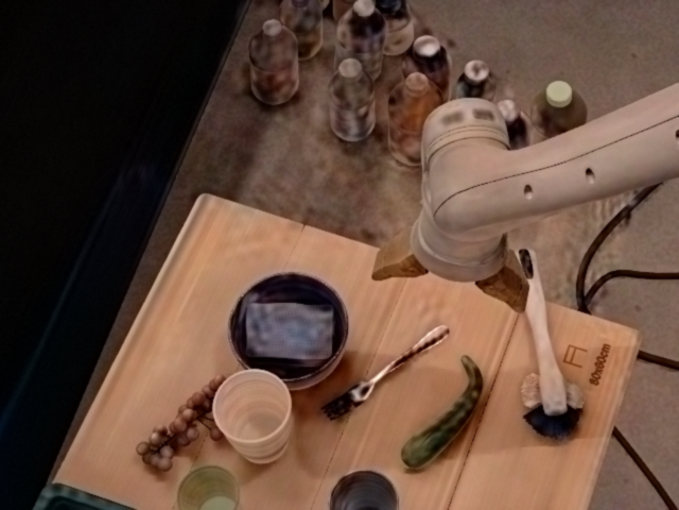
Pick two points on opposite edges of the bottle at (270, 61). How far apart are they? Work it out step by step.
Actual size ≈ 8.3 cm
Endpoints: (249, 62), (297, 61)
Size in pixels = √((297 - 249)² + (62 - 61)²) = 48 px
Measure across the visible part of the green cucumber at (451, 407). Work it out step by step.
Actual size ≈ 14.8 cm
Endpoints: (412, 468), (478, 367)
Size in pixels = √((478 - 412)² + (468 - 367)²) = 121 px
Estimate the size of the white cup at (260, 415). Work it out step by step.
Actual size ≈ 8.6 cm
Endpoints: (213, 414), (290, 417)
Size in pixels = √((290 - 213)² + (417 - 414)²) = 77 px
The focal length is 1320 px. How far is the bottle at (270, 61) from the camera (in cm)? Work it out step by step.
Distance = focal length · actual size / size in pixels = 1320 · 8.3 / 48 = 228.3 cm
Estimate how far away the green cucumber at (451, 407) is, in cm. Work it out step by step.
Distance = focal length · actual size / size in pixels = 1320 · 14.8 / 121 = 161.5 cm
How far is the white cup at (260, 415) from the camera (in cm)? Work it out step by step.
Distance = focal length · actual size / size in pixels = 1320 · 8.6 / 77 = 147.4 cm
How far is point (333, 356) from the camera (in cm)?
152.4
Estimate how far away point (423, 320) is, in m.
1.624
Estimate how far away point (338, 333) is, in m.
1.588
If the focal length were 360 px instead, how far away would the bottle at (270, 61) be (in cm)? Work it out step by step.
Distance = focal length · actual size / size in pixels = 360 · 8.3 / 48 = 62.3 cm
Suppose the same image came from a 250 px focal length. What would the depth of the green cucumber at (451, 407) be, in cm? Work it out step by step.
Distance = focal length · actual size / size in pixels = 250 · 14.8 / 121 = 30.6 cm
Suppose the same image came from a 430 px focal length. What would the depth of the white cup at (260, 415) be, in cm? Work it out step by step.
Distance = focal length · actual size / size in pixels = 430 · 8.6 / 77 = 48.0 cm
